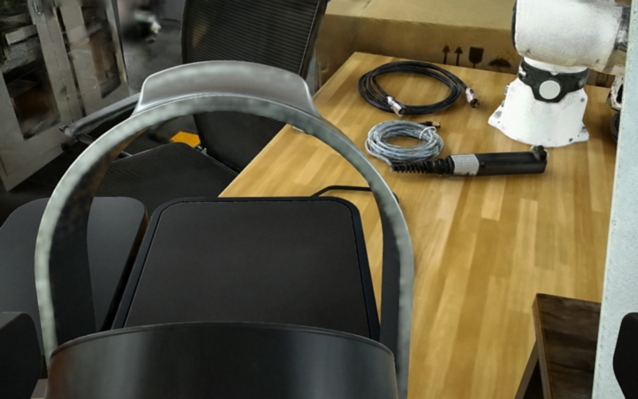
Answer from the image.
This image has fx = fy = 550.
Question: Does the TCP fall short of the black coffee machine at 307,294 after 330 millimetres along its heading?
Answer: No

Question: how far left-right is the surface at 149,293 relative to the hand
(Unit: millimeters) Count right as positive.
Answer: -82

Question: How far is the black coffee machine displaced sideways from the gripper fingers in millimeters? Use signs: + is right.
Answer: -7

Question: If the hand keeps moving straight where it points, how far until the fingertips are level with the surface at 620,305 in millimeters?
Answer: 183

Question: From where this photo was taken, how far away is the surface at 149,293 in millimeters?
Answer: 260

Question: Side of the surface at 399,249 with respect to the end effector: left or right?
Answer: right

Question: Which direction and how far sideways to align the fingertips with the surface at 620,305 in millimeters? Positive means right.
Answer: +159

Question: The surface at 399,249 — depth in millimeters?
Answer: 174

